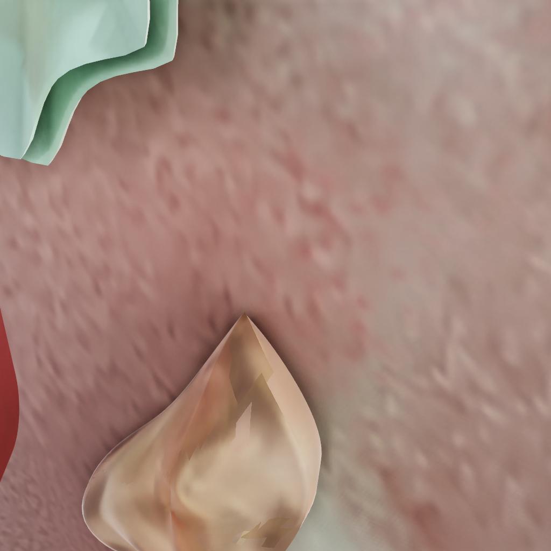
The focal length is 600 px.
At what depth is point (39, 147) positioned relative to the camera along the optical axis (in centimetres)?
15.1

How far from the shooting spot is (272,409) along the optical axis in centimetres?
16.6

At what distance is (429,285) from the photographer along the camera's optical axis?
163 mm

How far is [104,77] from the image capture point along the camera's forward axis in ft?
0.445

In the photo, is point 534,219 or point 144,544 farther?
point 144,544

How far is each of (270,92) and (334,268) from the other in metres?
0.051

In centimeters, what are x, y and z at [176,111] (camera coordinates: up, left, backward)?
(4.6, 2.8, -16.9)

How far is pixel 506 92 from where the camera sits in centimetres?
14.1

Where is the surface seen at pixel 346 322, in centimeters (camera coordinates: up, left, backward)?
(-1.4, -2.1, -17.5)

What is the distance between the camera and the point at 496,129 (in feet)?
0.473

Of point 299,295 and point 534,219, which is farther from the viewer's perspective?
point 299,295

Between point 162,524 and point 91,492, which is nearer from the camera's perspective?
point 162,524

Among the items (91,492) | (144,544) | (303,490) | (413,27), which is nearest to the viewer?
(413,27)

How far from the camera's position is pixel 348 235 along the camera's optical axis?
16.6 cm

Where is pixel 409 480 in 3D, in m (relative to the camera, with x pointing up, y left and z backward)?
(-0.064, -0.042, -0.188)

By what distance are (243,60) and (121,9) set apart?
0.118 ft

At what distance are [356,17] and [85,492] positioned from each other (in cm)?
18.4

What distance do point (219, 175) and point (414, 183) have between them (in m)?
0.055

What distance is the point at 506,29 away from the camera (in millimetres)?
136

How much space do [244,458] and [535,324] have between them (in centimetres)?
8.6

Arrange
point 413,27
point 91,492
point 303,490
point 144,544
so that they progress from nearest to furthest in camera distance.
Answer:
point 413,27 < point 303,490 < point 144,544 < point 91,492

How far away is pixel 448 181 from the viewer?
0.152 metres

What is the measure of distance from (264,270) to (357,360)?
0.038 m
